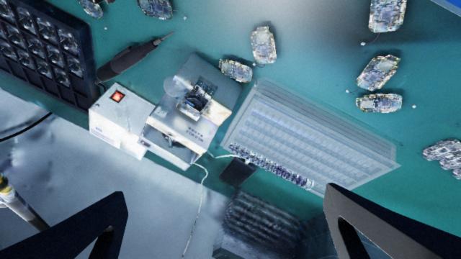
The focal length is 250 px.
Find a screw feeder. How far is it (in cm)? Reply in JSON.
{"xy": [204, 98], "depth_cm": 46.4}
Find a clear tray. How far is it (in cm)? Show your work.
Location: (303, 146)
Edges: (235, 117), (364, 183)
Size in the image = √((364 - 235)² + (183 - 117)²) = 145 px
Actual size ≈ 30.7 cm
Depth = focal length · actual size / size in the image = 250 · 30.7 / 145 = 52.9 cm
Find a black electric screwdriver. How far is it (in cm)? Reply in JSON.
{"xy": [122, 65], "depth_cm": 55.0}
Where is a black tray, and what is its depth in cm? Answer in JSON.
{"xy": [78, 98], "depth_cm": 74.6}
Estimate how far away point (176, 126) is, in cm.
47.0
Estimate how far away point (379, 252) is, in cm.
69.5
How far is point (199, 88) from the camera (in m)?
0.47
